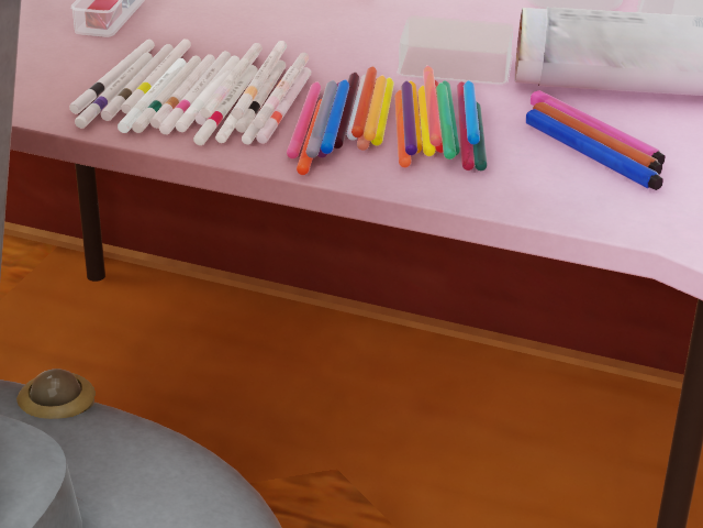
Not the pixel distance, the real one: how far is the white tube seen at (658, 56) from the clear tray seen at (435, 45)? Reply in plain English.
I get 17.7 centimetres.
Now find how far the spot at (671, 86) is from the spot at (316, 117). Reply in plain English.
roughly 28.6 centimetres
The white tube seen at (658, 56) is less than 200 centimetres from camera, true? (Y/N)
Y
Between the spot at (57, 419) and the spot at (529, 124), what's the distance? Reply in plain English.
Roughly 44.5 centimetres in a straight line.
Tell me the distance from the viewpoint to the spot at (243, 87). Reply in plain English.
Its depth is about 108.3 centimetres.
